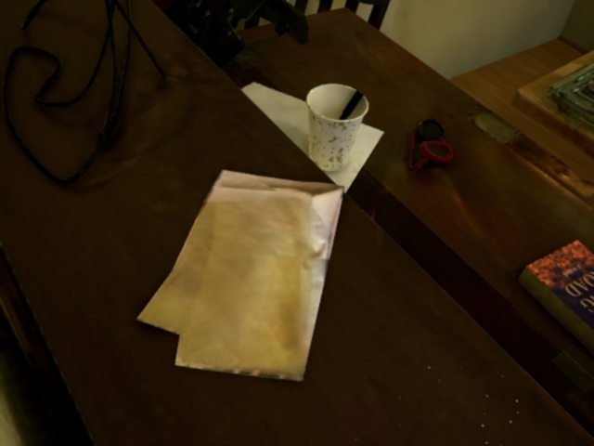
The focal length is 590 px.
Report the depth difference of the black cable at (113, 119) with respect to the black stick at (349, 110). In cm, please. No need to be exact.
-32 cm
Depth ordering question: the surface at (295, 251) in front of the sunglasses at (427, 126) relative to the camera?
yes
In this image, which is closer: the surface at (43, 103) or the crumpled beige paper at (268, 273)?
the crumpled beige paper at (268, 273)
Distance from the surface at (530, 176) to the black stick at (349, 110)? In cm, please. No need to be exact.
32 cm
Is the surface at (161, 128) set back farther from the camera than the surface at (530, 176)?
no
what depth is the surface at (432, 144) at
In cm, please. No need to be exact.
93 cm
